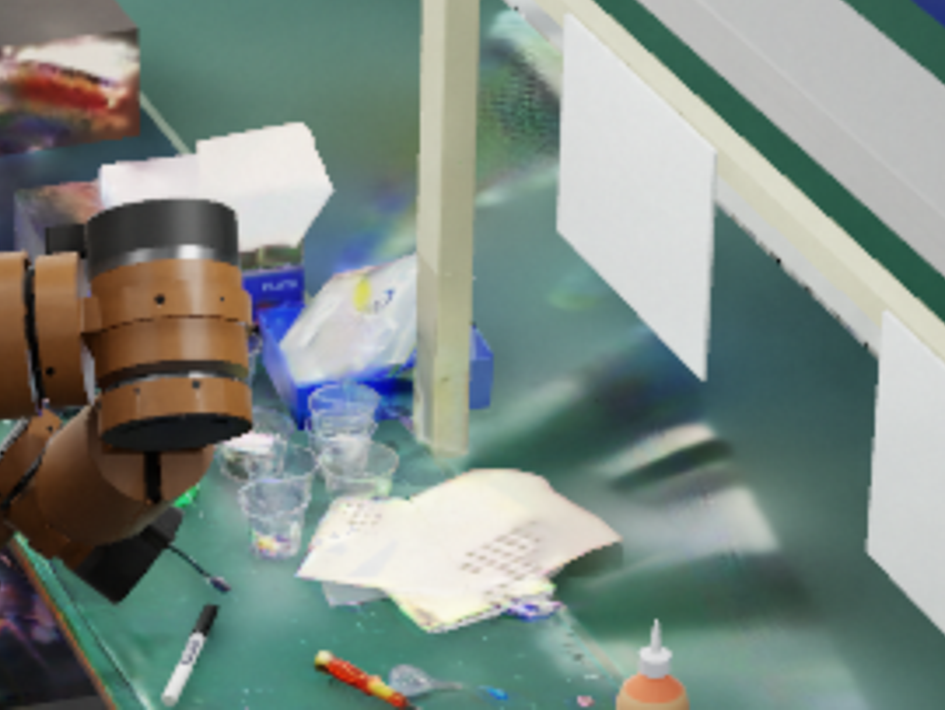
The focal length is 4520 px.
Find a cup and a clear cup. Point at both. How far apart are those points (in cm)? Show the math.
Cup: at (351, 403), depth ≈ 433.7 cm
Clear cup: at (281, 463), depth ≈ 427.6 cm
Offset in the image plane ≈ 8.2 cm
Depth offset = 433.7 − 427.6 = 6.1 cm
Distance = √(offset in the image plane² + depth offset²) = √(8.2² + 6.1²) = 10.2 cm
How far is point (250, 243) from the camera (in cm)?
446.9
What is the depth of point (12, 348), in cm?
352.0
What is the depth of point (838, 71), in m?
2.836
